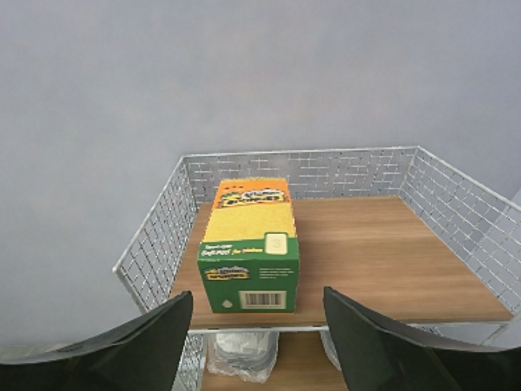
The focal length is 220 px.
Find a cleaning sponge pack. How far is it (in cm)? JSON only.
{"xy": [239, 273], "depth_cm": 15.6}
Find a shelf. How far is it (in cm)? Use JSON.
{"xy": [396, 269], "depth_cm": 22.1}
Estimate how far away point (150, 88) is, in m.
0.254
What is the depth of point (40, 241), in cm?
38.4
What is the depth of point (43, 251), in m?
0.398
